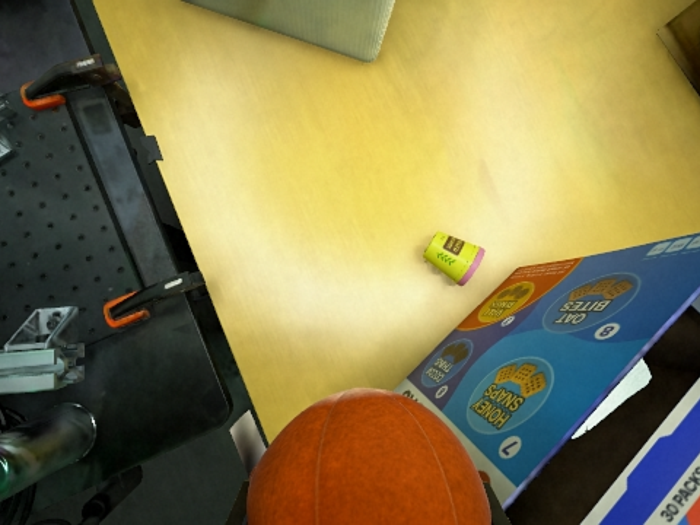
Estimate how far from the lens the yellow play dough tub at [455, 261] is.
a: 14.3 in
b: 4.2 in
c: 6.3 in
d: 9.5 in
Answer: a
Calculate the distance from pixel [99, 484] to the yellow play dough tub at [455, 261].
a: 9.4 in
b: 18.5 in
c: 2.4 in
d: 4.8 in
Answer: b
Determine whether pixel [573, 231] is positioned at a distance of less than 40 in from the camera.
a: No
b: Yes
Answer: b
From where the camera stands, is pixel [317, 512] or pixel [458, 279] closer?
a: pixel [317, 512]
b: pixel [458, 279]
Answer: a
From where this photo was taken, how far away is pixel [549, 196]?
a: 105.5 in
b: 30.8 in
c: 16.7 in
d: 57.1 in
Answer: c
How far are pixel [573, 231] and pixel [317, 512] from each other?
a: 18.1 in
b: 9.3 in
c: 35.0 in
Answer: a
